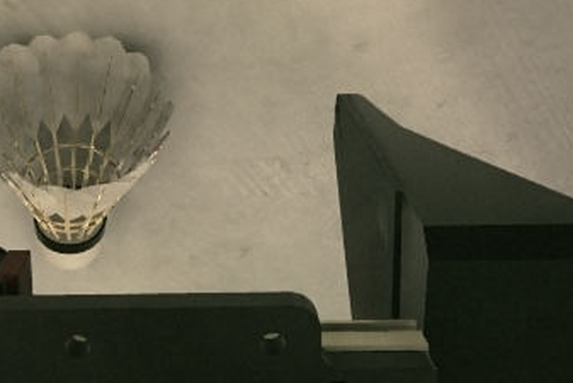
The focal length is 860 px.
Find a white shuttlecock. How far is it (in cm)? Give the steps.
Pixel: (77, 239)
Opposite edges: (18, 195), (114, 39)
Size in pixels = √((114 − 18)² + (195 − 39)²) = 183 px
True size ≈ 6.2 cm
Distance = focal length × true size ÷ size in pixels = 860 × 6.2 ÷ 183 = 29.1 cm
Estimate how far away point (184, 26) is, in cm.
29.1
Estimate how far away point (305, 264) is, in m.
0.366
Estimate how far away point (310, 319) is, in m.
0.087
